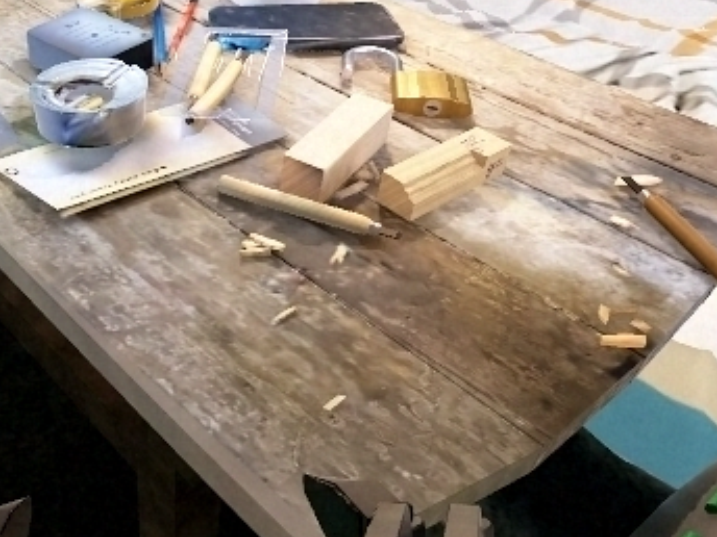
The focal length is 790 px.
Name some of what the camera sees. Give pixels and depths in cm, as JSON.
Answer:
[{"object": "blue-grey box", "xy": [88, 23], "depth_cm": 65.5}, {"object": "pale carved wood block", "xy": [417, 175], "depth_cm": 54.6}, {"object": "clear plastic packaging", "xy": [228, 113], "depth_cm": 57.9}, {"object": "printed card", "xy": [115, 165], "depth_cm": 53.8}, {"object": "round ashtray", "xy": [96, 98], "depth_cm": 57.5}]

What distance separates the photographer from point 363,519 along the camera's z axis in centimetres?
17.7

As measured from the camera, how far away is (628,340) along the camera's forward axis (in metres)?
0.482

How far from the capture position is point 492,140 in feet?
1.951

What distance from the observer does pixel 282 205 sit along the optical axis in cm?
52.6

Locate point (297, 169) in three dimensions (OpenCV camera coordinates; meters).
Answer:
(-0.044, -0.066, 0.532)

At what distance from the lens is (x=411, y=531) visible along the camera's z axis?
0.162m

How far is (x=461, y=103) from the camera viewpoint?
0.652m

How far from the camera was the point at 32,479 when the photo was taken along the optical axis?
62.5 cm

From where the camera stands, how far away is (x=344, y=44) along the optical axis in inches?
28.90
